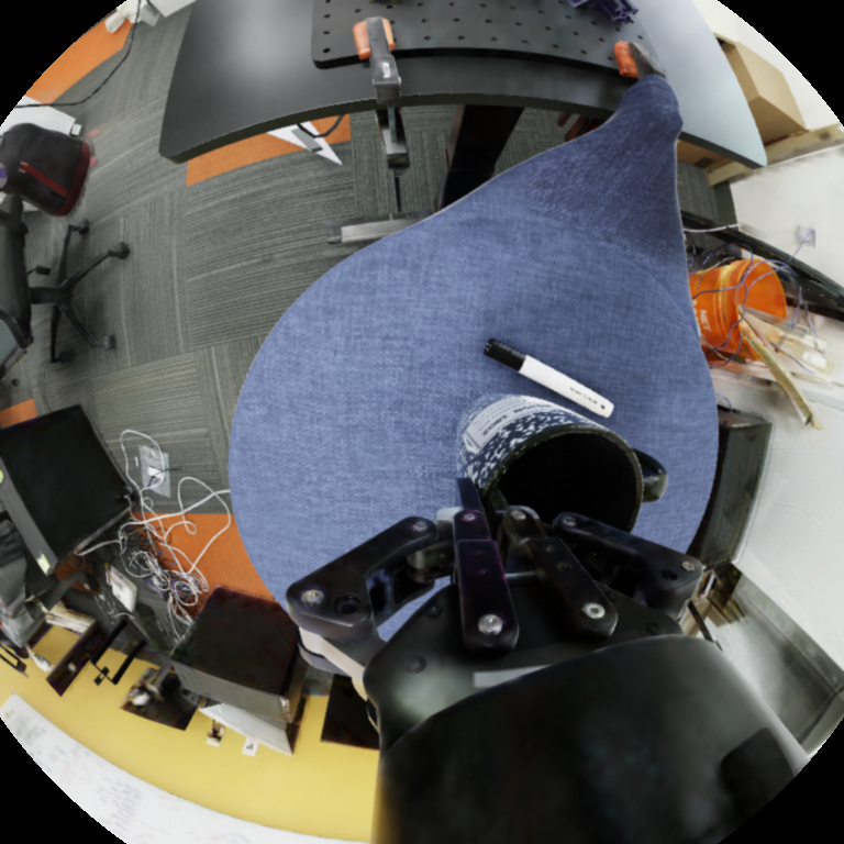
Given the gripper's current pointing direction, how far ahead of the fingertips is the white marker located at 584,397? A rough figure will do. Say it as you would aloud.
Fifteen centimetres.

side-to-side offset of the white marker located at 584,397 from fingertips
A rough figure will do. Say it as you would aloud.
Thirteen centimetres to the right.

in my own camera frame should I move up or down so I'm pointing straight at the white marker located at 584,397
Up.

